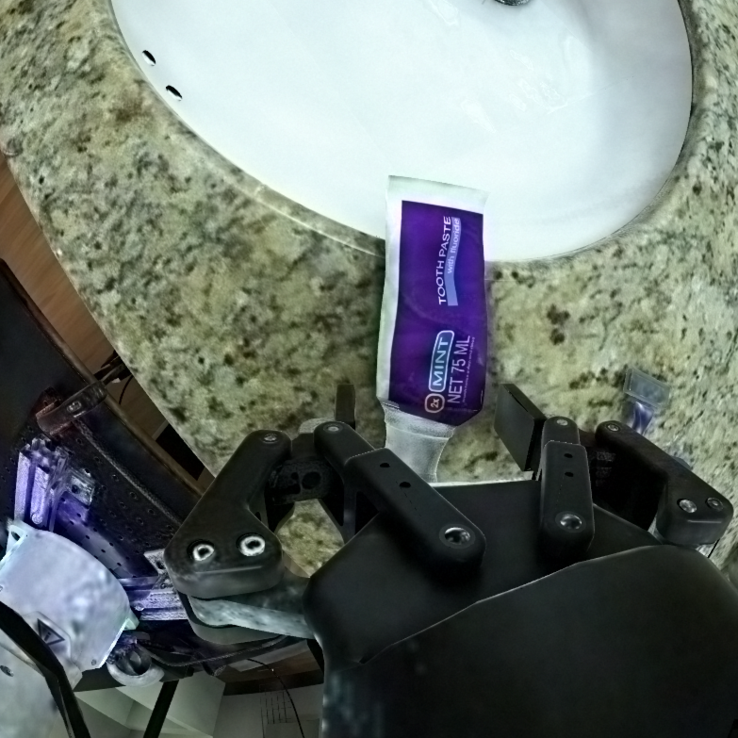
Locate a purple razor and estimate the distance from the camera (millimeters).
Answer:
(660, 398), 200 millimeters

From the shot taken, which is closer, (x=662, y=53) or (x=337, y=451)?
(x=337, y=451)

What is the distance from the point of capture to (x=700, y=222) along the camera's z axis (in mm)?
170

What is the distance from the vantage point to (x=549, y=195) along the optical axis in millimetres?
250

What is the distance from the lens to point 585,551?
0.069m

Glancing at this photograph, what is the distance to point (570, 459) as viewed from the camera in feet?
0.309

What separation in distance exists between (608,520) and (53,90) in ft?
0.965

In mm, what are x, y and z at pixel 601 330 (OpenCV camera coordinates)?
(126, -20, 192)

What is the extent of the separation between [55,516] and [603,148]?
661mm

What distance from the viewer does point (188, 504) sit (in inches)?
14.37

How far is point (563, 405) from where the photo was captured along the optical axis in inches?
8.14

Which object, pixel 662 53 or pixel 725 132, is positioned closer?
pixel 725 132

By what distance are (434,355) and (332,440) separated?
0.267 ft

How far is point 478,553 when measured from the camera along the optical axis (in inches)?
2.63

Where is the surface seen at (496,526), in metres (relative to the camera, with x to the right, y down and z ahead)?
(0.029, 0.035, 0.082)

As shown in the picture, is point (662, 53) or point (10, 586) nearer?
point (662, 53)

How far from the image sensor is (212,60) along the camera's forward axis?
0.200 meters

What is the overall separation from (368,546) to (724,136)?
11.59 inches
